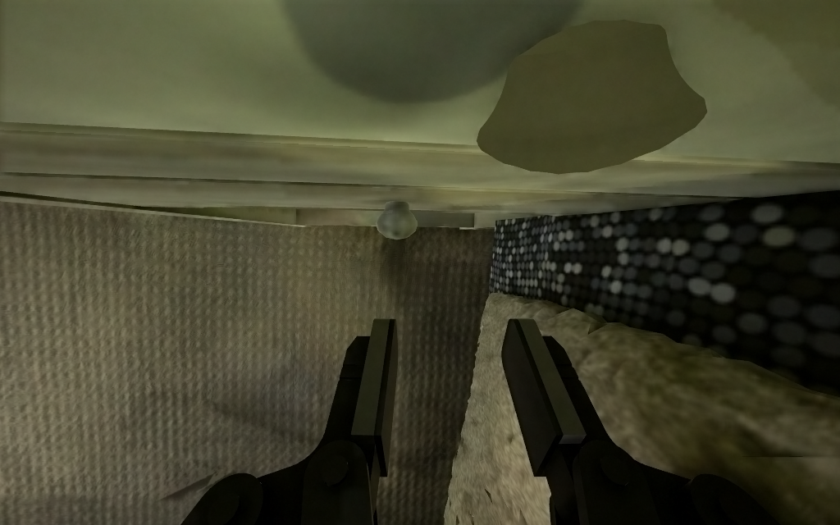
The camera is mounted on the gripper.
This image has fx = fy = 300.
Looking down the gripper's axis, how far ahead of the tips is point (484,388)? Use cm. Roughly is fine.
Around 7 centimetres.
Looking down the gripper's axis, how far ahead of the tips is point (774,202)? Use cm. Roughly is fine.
Around 3 centimetres.
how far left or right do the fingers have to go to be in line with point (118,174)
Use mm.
Left 87 millimetres.
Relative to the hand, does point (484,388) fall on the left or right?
Right.
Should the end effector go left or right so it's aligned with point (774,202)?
Right.
